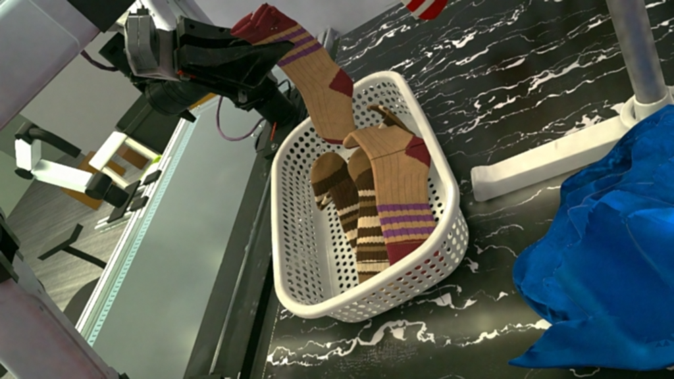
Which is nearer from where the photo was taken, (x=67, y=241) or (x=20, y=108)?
(x=20, y=108)

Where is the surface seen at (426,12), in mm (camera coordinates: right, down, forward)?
(119, -236, 592)

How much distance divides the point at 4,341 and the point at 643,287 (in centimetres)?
50.1

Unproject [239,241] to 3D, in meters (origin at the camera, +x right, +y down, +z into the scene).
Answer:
(-0.171, 0.092, 0.781)

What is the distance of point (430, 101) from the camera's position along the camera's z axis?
0.687 metres

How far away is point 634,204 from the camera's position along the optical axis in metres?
0.279

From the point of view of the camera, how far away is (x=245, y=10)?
108.4 cm

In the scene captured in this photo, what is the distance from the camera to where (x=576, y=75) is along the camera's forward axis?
540mm

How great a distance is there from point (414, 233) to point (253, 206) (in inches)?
15.38

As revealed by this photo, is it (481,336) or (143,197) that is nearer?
(481,336)

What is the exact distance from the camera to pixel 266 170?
2.850ft

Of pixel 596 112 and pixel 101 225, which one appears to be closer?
pixel 596 112

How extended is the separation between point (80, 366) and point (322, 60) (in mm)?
426

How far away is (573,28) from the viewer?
58.7 centimetres

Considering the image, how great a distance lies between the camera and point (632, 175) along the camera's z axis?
0.386m

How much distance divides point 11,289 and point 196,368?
1.142 feet

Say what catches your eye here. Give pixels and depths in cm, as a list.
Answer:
- white perforated basket (345,300): 44.5 cm

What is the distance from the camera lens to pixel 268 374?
57.5 cm
